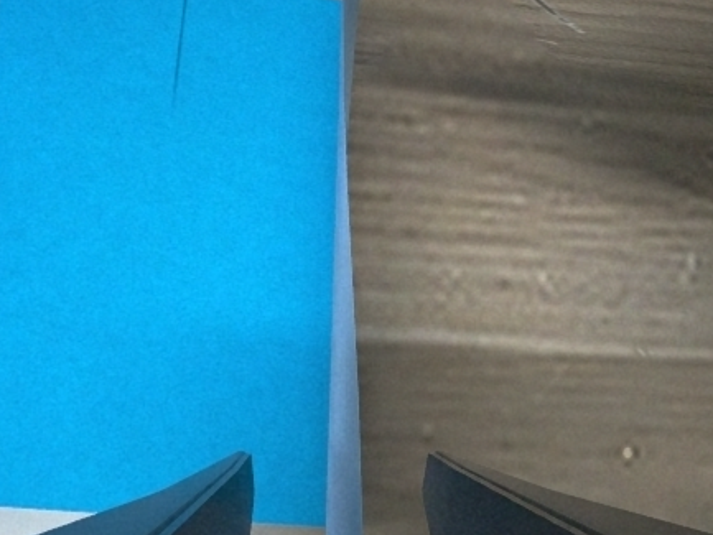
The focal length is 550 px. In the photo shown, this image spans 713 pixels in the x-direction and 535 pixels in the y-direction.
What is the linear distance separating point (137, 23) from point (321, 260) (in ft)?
0.39

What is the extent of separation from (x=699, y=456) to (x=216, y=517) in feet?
0.75

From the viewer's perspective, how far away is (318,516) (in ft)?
0.60

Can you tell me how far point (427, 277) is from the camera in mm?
221

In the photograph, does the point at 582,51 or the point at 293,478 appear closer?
the point at 293,478

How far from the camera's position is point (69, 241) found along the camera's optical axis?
0.19 metres

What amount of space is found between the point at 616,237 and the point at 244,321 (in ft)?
0.54

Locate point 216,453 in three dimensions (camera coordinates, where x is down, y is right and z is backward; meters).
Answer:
(0.063, -0.048, -0.181)

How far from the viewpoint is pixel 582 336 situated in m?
0.23

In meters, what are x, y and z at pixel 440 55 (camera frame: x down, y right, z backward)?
(-0.095, 0.037, -0.254)

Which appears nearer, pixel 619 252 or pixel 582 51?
pixel 619 252

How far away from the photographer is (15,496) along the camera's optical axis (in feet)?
0.53

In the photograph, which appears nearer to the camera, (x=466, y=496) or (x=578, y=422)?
(x=466, y=496)

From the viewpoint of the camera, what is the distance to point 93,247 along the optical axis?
19.1cm

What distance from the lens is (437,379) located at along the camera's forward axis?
21.0 cm

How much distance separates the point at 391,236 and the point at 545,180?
0.08 meters

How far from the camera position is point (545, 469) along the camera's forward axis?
0.21m

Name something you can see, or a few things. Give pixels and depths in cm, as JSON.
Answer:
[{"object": "blue folded card", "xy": [172, 163], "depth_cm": 20.6}]
